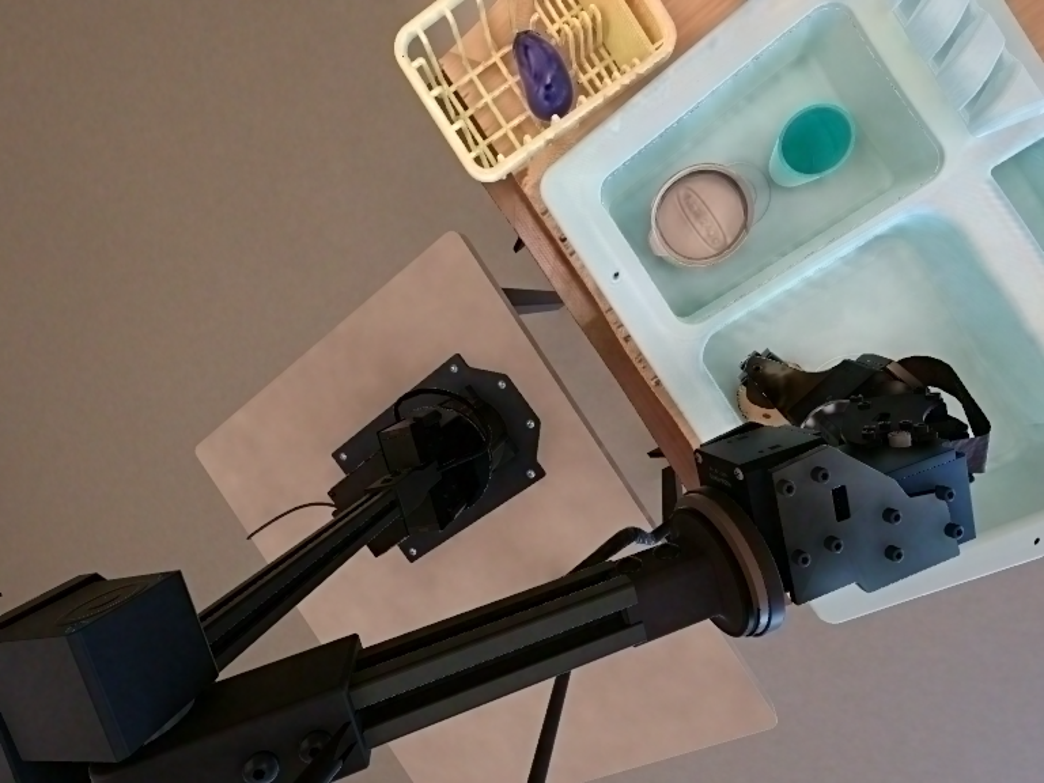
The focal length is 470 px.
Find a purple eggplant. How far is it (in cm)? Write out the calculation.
Position in the image: (534, 70)
Edge pixels: (520, 80), (566, 67)
Size in the image = √((566 − 520)² + (80 − 67)²) = 48 px
Real size ≈ 3.7 cm
Distance = focal length × real size ÷ size in the image = 470 × 3.7 ÷ 48 = 36.2 cm
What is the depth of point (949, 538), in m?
0.155
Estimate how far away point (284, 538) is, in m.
0.608
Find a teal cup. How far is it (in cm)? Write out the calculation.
Position in the image: (814, 131)
Edge pixels: (795, 114), (825, 174)
Size in the image = √((825 − 795)² + (174 − 114)²) = 67 px
Real size ≈ 4.1 cm
Distance = focal length × real size ÷ size in the image = 470 × 4.1 ÷ 67 = 28.8 cm
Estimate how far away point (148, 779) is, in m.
0.117
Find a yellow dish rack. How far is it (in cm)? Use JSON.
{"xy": [640, 45], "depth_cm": 34.3}
